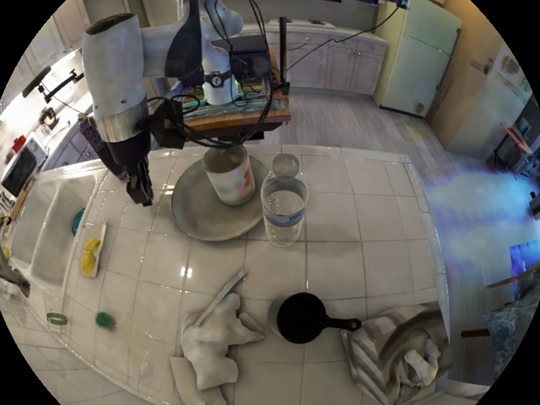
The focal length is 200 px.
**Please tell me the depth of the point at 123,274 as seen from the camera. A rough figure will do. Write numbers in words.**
thirty-three centimetres

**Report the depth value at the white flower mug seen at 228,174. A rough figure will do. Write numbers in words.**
thirty-two centimetres

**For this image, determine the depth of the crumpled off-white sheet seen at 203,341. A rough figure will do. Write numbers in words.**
twenty-five centimetres

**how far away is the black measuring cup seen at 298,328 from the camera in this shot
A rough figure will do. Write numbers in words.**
twenty-eight centimetres

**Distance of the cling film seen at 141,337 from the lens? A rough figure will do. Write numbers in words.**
twenty-six centimetres

